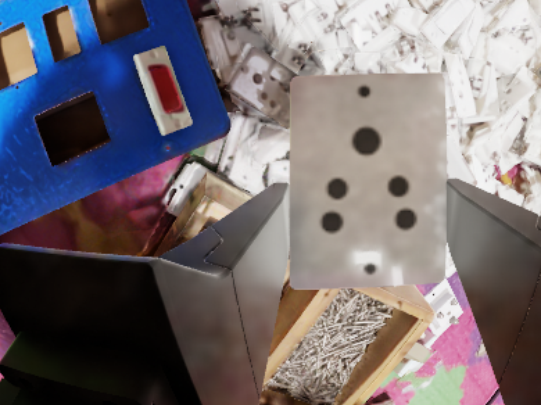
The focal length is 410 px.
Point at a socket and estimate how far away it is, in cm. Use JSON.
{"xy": [376, 135], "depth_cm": 10.8}
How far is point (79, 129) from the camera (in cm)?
27.3
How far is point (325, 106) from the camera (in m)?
0.11
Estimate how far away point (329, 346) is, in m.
0.32
